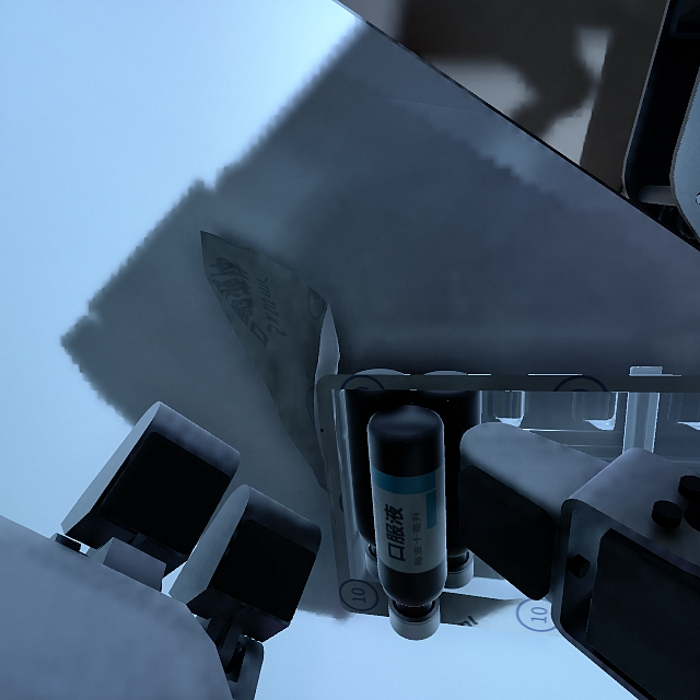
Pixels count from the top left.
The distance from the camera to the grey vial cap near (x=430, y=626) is thirteen centimetres.
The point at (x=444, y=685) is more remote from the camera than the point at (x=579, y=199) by six centimetres.
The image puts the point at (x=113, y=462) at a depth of eleven centimetres.
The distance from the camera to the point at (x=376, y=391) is twelve centimetres.
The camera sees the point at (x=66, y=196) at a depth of fourteen centimetres.
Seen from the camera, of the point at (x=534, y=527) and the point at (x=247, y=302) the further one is the point at (x=247, y=302).
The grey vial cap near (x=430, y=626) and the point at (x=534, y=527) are six centimetres apart.
